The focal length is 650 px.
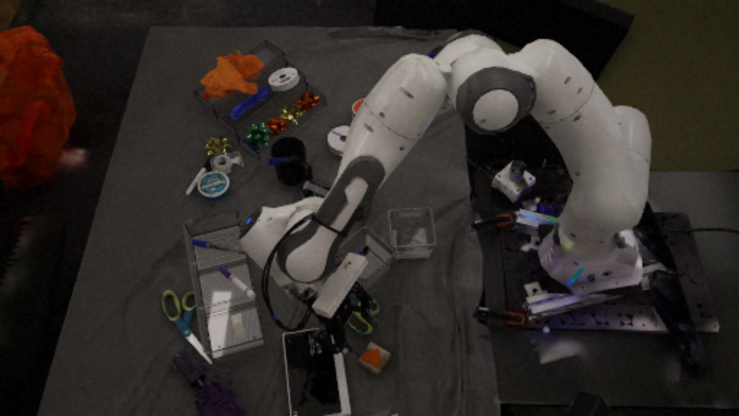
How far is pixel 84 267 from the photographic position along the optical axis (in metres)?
1.514

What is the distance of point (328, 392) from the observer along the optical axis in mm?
1334

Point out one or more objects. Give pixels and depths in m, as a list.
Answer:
- small clear tape dispenser [224,158]: 1.663 m
- clear tray [274,97]: 1.711 m
- small square block [381,356]: 1.375 m
- crumpled orange cloth [228,74]: 1.669 m
- purple umbrella [224,405]: 1.274 m
- clear box [406,218]: 1.530 m

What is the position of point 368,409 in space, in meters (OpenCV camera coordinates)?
(-0.001, 0.411, 1.334)

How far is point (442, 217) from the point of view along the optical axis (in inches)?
62.45

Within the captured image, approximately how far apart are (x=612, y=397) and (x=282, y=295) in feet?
2.411

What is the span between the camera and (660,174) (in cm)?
165.1

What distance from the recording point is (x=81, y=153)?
2.610 meters

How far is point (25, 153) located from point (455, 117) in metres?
1.463

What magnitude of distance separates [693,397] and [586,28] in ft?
3.619

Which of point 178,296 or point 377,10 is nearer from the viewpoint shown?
point 178,296

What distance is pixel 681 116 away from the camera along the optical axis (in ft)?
5.856

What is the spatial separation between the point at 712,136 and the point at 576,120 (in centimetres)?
92.0

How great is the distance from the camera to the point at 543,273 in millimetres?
1482

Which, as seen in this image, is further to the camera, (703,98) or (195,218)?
(703,98)

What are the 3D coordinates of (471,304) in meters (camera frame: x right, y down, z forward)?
(0.225, 0.212, 1.442)

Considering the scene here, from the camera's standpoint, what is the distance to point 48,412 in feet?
4.372

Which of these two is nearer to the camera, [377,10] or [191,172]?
[191,172]
